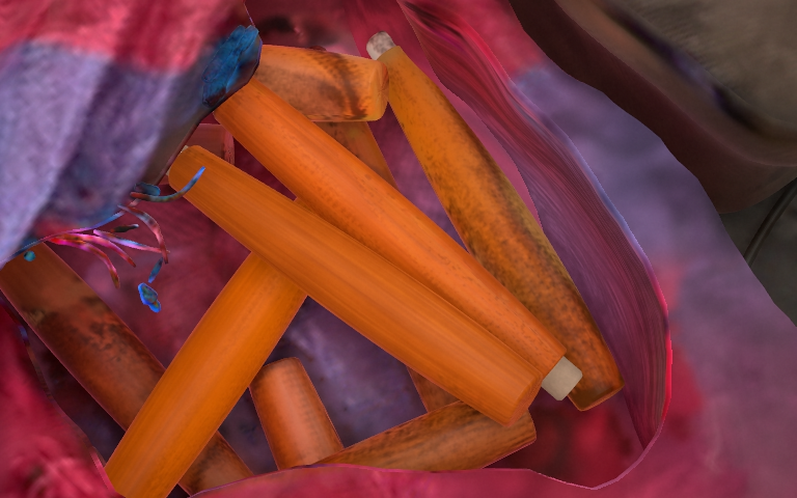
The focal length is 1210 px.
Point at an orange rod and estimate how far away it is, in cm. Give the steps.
Pixel: (473, 361)
Opposite edges: (332, 312), (373, 252)
Apparent span = sqrt((373 - 332)^2 + (312 - 252)^2) = 73 px
Physical span ≈ 2.7 cm
Distance from the camera = focal length * physical span / apparent span = 1210 * 2.7 / 73 = 44.8 cm
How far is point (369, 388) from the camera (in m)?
0.492
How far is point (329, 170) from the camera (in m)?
0.458
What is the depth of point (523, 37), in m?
0.415
